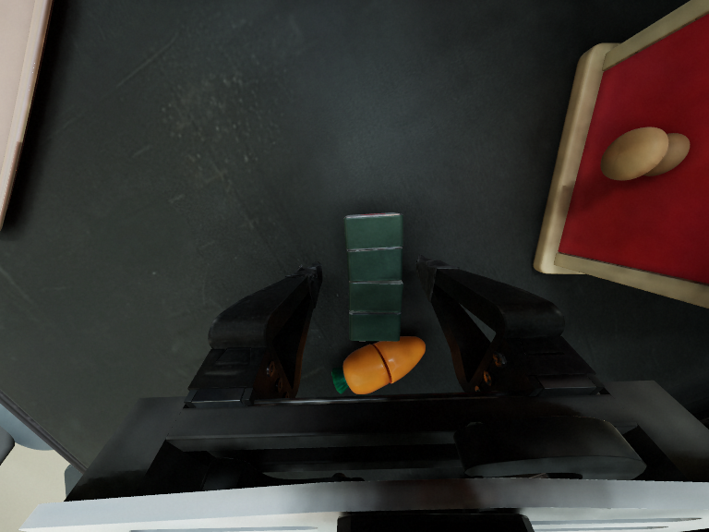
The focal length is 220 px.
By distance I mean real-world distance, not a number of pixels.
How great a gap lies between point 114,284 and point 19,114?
126 millimetres

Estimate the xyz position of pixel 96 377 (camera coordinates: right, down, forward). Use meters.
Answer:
(-0.254, 0.109, 0.214)

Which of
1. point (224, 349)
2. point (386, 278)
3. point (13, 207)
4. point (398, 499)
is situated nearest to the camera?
point (398, 499)

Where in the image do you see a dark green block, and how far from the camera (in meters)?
(372, 271), 0.144 meters

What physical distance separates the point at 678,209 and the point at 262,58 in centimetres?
25.0

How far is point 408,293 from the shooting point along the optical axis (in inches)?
7.47

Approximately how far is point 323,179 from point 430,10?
125 mm

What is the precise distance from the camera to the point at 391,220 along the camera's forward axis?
135 millimetres

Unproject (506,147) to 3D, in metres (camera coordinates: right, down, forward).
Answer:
(0.112, -0.087, 0.160)

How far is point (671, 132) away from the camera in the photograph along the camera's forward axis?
10.8cm

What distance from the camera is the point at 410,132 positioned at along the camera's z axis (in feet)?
0.519

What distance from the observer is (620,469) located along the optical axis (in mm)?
45

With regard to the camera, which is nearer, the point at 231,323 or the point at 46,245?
the point at 231,323

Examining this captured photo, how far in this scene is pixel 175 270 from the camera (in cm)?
18.6

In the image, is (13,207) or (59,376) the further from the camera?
(59,376)

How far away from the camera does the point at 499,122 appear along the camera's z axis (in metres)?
0.156

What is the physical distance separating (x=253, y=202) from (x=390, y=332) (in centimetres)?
14.5

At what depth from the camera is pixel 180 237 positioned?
0.587 feet
